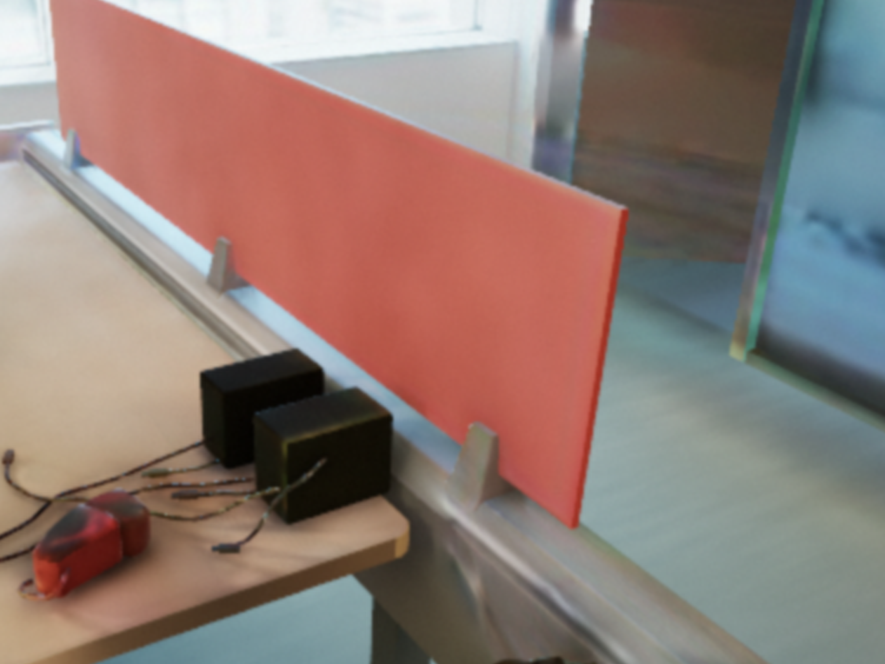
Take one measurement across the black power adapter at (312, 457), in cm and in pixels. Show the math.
Actual size ~ 15.0 cm
Edge pixels: (254, 473), (392, 436)
Apparent size = sqrt((392 - 254)**2 + (473 - 436)**2) = 143 px
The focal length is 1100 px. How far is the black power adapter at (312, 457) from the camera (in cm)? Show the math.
Distance from the camera = focal length * actual size / apparent size = 1100 * 15.0 / 143 = 115.4 cm
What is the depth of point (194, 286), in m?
1.614
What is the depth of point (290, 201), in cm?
135.3
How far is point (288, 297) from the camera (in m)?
1.416
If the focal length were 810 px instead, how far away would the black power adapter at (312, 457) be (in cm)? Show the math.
Distance from the camera = focal length * actual size / apparent size = 810 * 15.0 / 143 = 85.0 cm
